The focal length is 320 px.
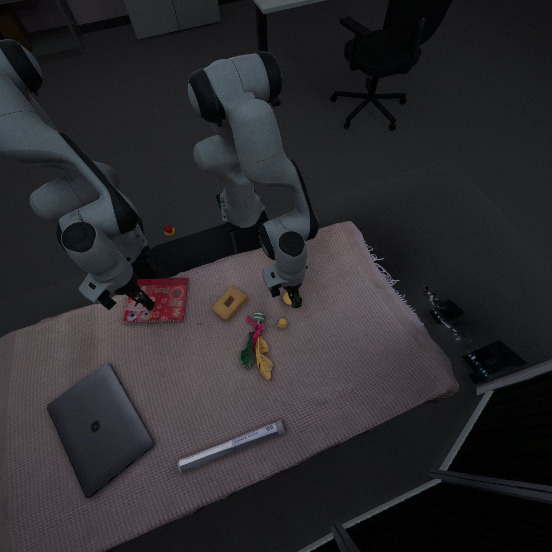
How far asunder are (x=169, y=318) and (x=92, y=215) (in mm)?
489

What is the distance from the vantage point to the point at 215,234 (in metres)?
2.00

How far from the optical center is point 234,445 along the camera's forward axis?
0.92 meters

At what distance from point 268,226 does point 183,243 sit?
120.3 centimetres

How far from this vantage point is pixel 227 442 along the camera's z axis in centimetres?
93.3

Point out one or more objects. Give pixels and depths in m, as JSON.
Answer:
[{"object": "long silver tube", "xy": [194, 463], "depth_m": 0.904}, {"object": "colourful feather shuttlecock", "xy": [261, 361], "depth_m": 1.047}, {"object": "yellow sponge block", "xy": [229, 311], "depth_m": 1.126}, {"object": "grey laptop", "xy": [84, 426], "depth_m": 0.972}]

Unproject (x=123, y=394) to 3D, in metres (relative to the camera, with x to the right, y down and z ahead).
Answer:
(-0.480, 0.375, 1.013)

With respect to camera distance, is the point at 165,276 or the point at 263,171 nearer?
the point at 263,171

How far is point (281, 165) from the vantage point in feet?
2.51

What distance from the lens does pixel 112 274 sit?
76.9 centimetres

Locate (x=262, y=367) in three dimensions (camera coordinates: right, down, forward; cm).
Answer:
(-4.4, 29.5, 103.8)

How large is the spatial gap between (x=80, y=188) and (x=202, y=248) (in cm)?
102.4

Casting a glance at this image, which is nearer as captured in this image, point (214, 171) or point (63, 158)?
point (63, 158)

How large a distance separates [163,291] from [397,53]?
218.9 centimetres

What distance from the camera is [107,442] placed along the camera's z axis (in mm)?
950

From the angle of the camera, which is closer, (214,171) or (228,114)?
(228,114)

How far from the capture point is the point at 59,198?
93.0 cm

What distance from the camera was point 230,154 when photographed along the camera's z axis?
1.01m
